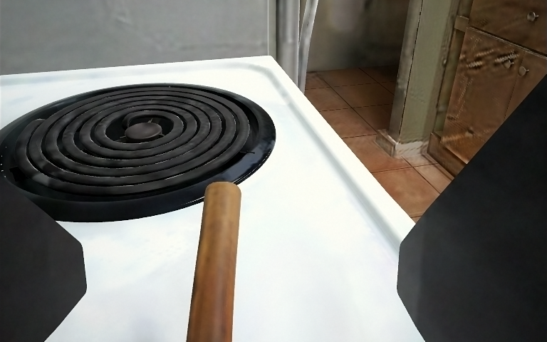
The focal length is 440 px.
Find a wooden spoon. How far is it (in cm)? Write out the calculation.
Pixel: (211, 254)
Opposite edges: (195, 261), (236, 263)
Apparent size = sqrt((236 - 195)^2 + (263 - 261)^2) = 41 px
Real size: about 1.4 cm
Distance = focal length * real size / apparent size = 440 * 1.4 / 41 = 15.0 cm
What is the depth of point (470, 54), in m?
1.75
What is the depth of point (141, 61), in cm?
74.4
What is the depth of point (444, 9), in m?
1.80
